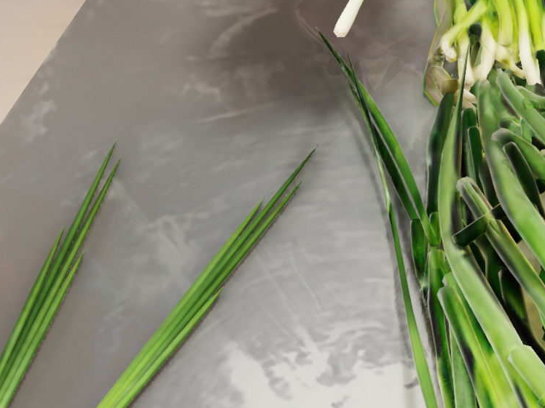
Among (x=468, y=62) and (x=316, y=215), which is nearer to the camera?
(x=316, y=215)

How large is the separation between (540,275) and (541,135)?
60 mm

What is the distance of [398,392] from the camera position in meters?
0.593

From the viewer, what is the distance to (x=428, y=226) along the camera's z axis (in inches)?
25.40

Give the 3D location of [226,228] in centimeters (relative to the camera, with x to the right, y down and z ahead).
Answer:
(-2.0, 1.1, 68.0)

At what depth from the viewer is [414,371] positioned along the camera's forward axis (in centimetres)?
60.3

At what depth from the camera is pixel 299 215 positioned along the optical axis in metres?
0.688

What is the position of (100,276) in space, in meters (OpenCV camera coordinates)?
(-0.072, 0.030, 0.651)

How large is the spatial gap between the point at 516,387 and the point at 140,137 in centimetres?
27.3

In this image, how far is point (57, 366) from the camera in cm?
60.3

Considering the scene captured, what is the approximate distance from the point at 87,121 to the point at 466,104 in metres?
0.182

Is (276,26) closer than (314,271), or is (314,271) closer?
(314,271)

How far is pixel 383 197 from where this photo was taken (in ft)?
2.298

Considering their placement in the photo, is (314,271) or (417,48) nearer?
(314,271)

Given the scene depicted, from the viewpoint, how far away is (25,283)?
0.647m

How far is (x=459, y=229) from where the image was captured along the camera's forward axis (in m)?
0.642

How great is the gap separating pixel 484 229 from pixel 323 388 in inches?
3.57

